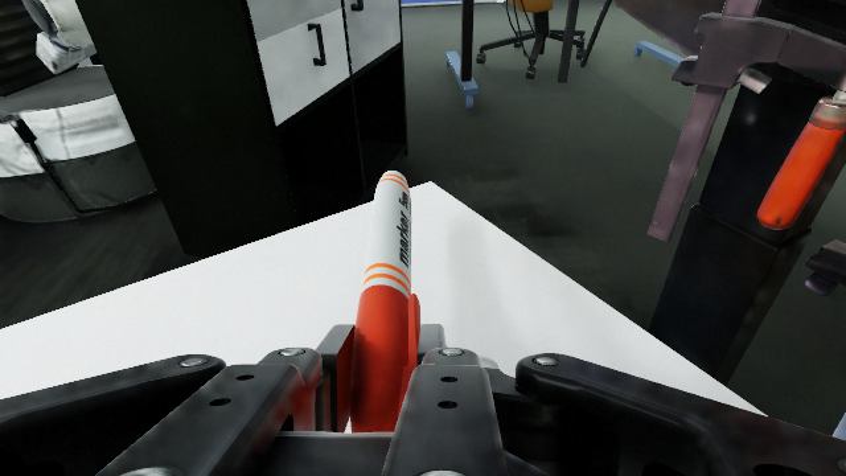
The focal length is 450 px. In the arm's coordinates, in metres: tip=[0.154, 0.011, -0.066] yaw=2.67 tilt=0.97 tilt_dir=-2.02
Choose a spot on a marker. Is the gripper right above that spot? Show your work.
Marker: pixel (386, 250)
Where the gripper would land: (389, 367)
Gap right in the image ≈ -0.002 m
Gap up in the image ≈ 0.037 m
Image right, in the arm's axes = (cos(yaw), sin(yaw)) = (cos(2.67), sin(2.67)) = (-0.891, 0.454)
Image up, in the arm's axes = (-sin(yaw), cos(yaw)) = (-0.454, -0.891)
Move = gap right × image right + gap up × image up = -0.002 × (-0.891, 0.454) + 0.037 × (-0.454, -0.891) = (-0.015, -0.034) m
New position = tip + move = (0.154, 0.011) + (-0.015, -0.034) = (0.139, -0.023) m
Length of the move = √((-0.015)² + (-0.034)²) = 0.037 m
Lined up (within 0.02 m)? 0.037 ≥ 0.02, so no
